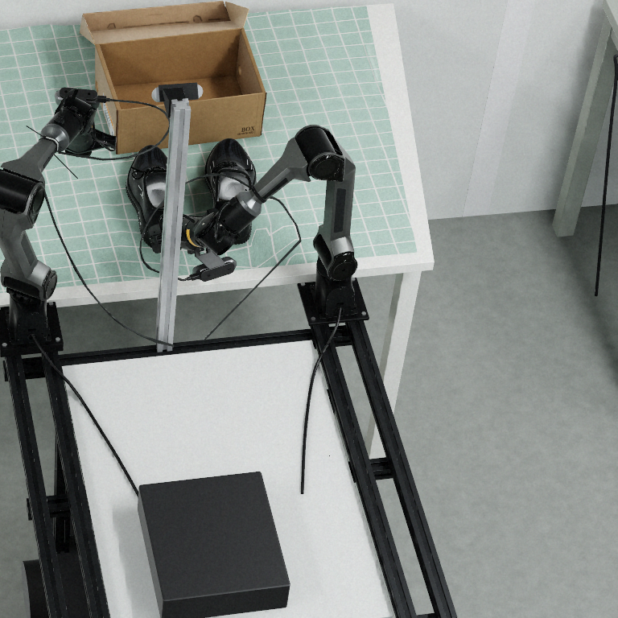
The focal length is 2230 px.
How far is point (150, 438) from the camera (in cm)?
423.8
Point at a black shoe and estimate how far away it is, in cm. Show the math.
Location: (227, 158)
Edge pixels: (210, 153), (255, 169)
Apparent size = √((255 − 210)² + (169 − 153)²) = 48 px
True size ≈ 10.3 cm
Depth = focal length × true size ÷ apparent size = 2230 × 10.3 ÷ 48 = 478.5 cm
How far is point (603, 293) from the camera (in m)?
5.530
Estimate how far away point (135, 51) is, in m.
4.751
